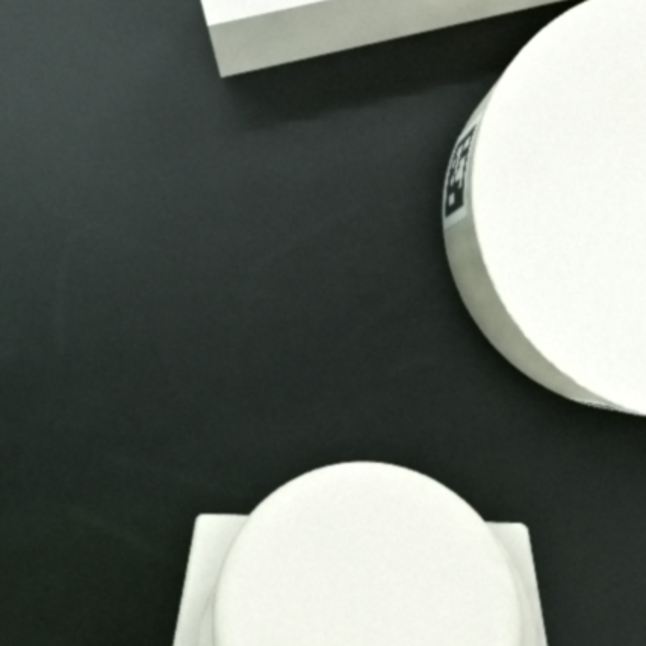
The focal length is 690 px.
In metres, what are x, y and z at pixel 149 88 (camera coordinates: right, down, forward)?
(-0.045, -0.061, 0.176)

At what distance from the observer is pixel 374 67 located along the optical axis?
7.06 inches

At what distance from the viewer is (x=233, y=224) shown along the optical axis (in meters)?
0.176

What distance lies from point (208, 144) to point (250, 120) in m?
0.013

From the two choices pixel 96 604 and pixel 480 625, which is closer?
pixel 480 625

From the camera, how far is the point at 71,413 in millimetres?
172

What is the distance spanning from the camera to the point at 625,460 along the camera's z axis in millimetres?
178

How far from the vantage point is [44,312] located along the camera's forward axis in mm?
173

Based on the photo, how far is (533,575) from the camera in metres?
0.069

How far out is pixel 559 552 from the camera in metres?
0.177

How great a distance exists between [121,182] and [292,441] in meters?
0.078

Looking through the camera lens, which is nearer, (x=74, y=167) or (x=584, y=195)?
(x=584, y=195)

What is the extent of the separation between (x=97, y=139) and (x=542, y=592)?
0.160 m

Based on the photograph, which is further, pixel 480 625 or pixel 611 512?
pixel 611 512

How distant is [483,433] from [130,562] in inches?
3.63

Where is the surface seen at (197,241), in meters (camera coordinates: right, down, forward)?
(-0.032, -0.021, 0.176)

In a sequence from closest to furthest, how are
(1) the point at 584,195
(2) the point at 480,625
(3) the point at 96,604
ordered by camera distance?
(2) the point at 480,625 < (1) the point at 584,195 < (3) the point at 96,604

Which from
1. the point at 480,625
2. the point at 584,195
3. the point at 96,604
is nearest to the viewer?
the point at 480,625

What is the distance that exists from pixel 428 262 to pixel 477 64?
55 millimetres

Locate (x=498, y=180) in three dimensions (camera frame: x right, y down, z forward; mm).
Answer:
(38, -31, 148)

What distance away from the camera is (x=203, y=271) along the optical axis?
0.175 meters

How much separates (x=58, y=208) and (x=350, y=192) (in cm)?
7.4

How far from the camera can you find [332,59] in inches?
7.05
